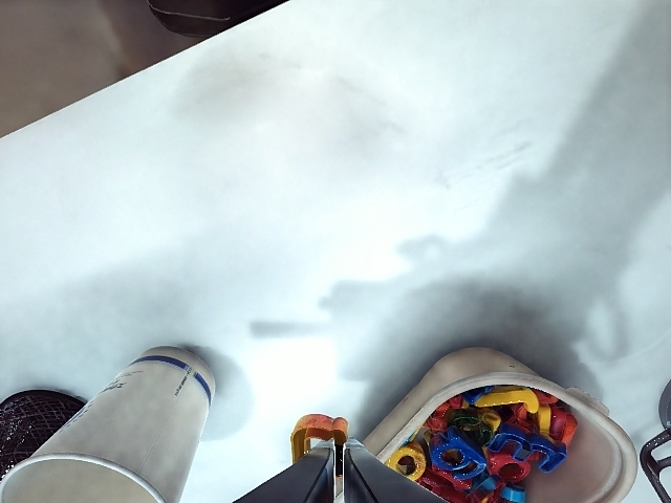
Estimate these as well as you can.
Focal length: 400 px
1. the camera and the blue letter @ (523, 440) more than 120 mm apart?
Yes.
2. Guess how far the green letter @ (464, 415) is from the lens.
About 206 mm.
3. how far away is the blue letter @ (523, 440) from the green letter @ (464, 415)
About 40 mm.
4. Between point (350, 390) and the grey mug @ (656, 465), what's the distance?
About 179 mm.
